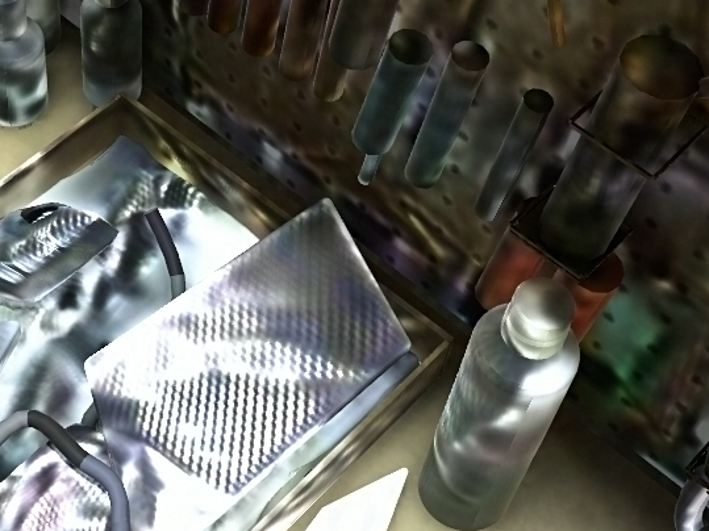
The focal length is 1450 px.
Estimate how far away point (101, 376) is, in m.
0.73
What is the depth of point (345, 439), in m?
0.72
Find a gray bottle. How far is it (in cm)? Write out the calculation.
Pixel: (503, 406)
Endpoints: (447, 402), (541, 440)
Size in pixels = √((541 − 447)² + (440 − 402)²) = 101 px
Physical size ≈ 4.6 cm
Distance from the camera = focal length × physical size / size in pixels = 1450 × 4.6 / 101 = 66.0 cm
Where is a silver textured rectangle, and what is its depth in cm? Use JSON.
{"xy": [283, 369], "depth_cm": 72.2}
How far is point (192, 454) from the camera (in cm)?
70.2
